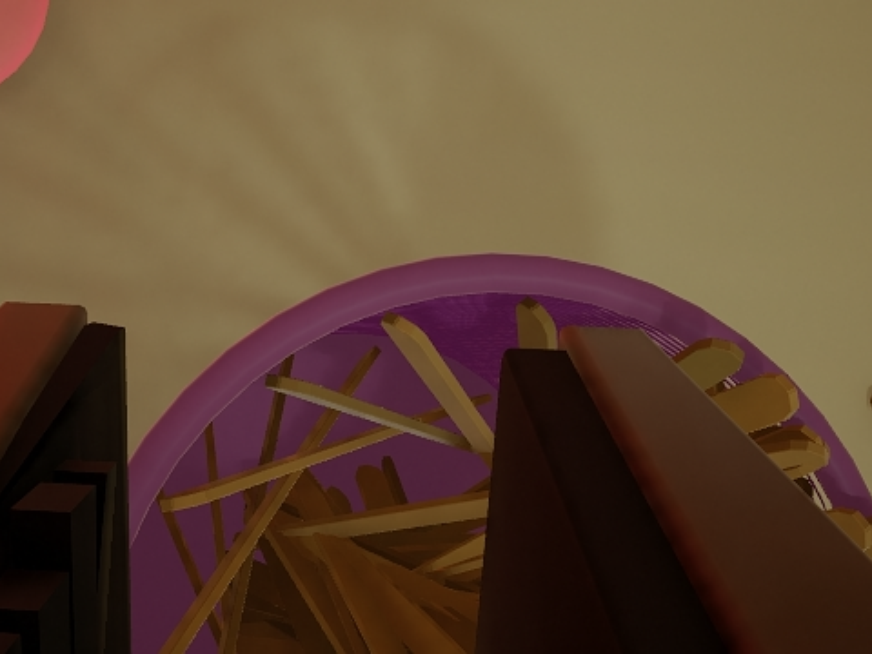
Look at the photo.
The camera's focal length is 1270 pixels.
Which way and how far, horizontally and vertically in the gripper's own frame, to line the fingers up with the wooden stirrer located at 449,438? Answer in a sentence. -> Move 1.7 cm to the right and 3.4 cm down.
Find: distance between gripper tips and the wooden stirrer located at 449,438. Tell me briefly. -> 10.5 cm.
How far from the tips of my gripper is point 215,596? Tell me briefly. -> Something like 7.9 cm.
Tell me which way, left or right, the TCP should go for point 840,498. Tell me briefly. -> right
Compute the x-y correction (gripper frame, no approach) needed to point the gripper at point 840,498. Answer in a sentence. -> To line the gripper up with point 840,498 in its own frame, it should move 5.5 cm to the right and 2.7 cm down.
